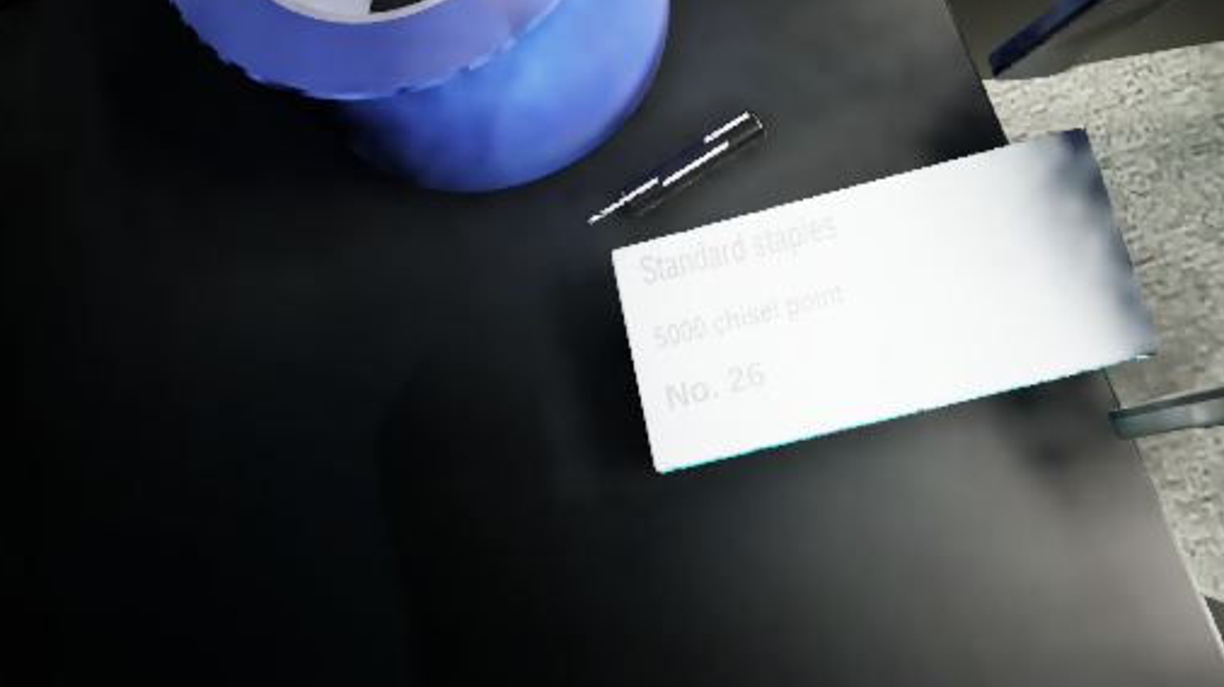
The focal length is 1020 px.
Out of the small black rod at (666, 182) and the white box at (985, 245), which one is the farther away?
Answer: the small black rod
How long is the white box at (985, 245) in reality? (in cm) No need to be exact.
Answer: 11 centimeters
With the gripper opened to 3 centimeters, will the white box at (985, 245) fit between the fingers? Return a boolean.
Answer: false
